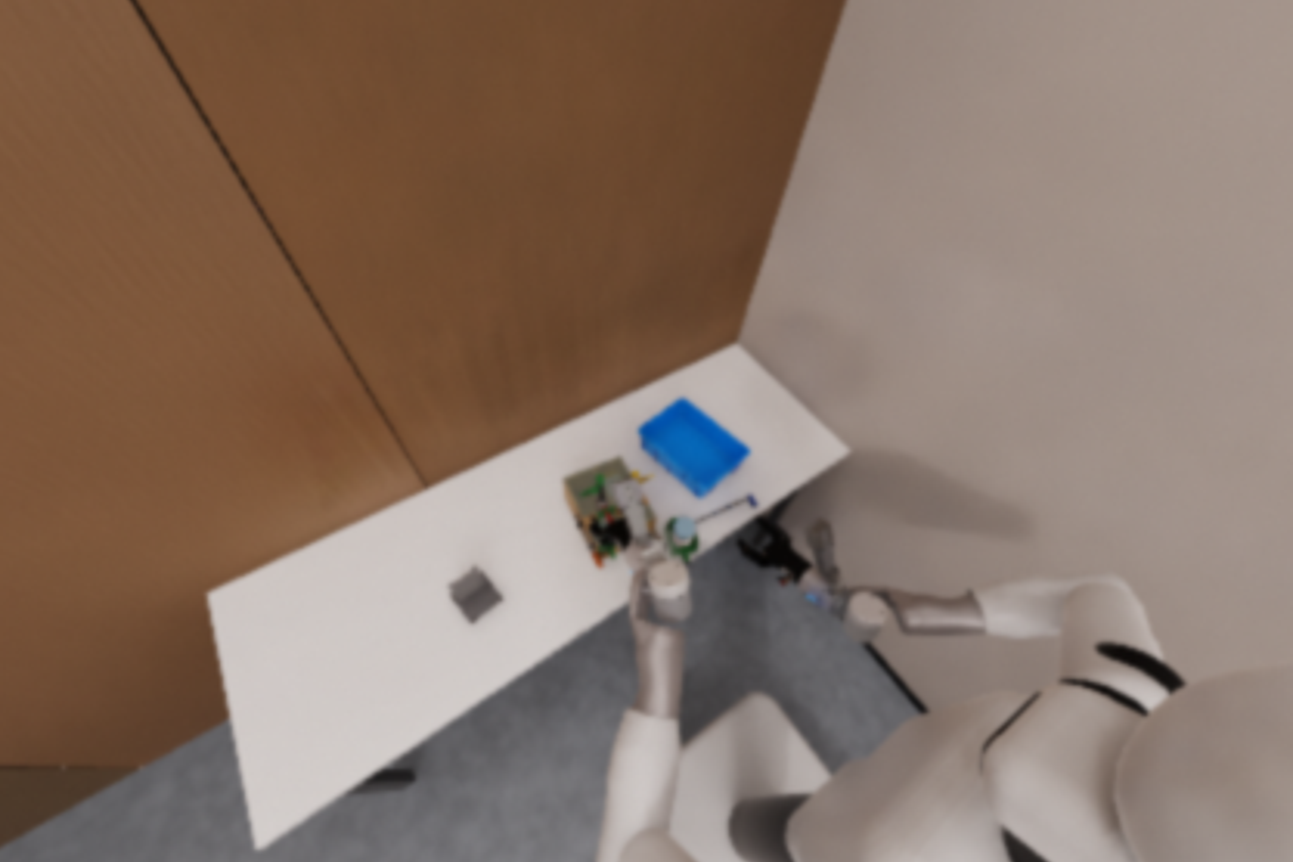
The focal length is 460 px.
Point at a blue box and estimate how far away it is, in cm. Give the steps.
Pixel: (677, 435)
Edges: (654, 417), (728, 476)
Size in the image = √((728 - 654)² + (476 - 417)²) = 95 px
Physical size ≈ 25.2 cm
Depth = focal length × physical size / size in the image = 460 × 25.2 / 95 = 122.0 cm
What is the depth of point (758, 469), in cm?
120.9
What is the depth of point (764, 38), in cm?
78.5
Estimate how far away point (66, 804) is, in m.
1.210
